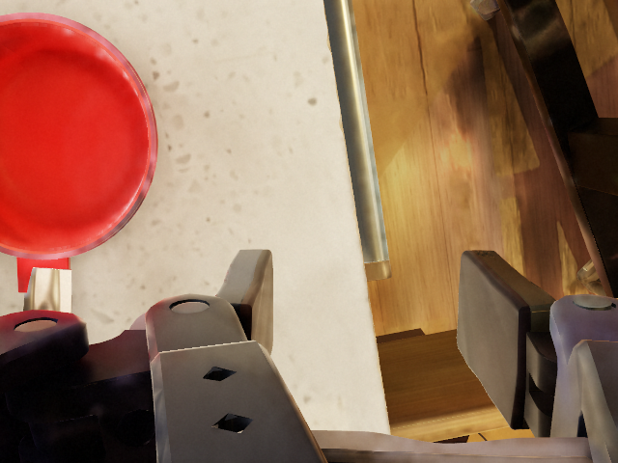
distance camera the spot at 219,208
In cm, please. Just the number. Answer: 20.3
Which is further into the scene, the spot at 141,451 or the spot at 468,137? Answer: spot at 468,137
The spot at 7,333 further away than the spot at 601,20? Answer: nope
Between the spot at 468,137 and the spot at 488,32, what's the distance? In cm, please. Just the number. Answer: 18.2
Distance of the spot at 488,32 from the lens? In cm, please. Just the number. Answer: 109.8
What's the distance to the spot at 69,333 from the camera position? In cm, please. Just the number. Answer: 7.9
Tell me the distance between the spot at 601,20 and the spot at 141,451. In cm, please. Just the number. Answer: 122.1
